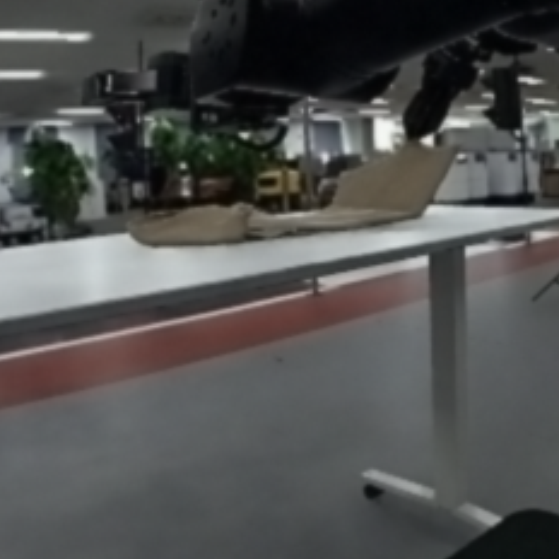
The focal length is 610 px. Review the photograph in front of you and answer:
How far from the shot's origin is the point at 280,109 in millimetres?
471

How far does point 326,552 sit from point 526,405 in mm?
1052

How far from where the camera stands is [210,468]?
186.1 cm

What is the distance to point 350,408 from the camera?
224.7 cm

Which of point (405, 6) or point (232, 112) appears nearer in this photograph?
point (405, 6)

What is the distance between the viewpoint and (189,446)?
203.1 centimetres

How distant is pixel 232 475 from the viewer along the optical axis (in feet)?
5.92

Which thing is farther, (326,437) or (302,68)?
(326,437)

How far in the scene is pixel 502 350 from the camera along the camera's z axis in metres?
2.69

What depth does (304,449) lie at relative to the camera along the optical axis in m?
1.94

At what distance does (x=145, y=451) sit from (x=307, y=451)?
0.55 metres

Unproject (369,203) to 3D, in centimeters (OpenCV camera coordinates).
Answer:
(16.2, -13.7, 108.6)

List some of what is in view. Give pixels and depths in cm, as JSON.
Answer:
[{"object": "crumpled tan cloth", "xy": [379, 193], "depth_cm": 107.2}]

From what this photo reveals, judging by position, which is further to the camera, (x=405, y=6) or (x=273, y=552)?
(x=273, y=552)

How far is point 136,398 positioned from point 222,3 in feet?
7.68

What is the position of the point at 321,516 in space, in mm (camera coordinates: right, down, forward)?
(95, 625, 1528)

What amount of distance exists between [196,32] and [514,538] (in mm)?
832

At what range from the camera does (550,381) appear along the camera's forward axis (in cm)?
222.7
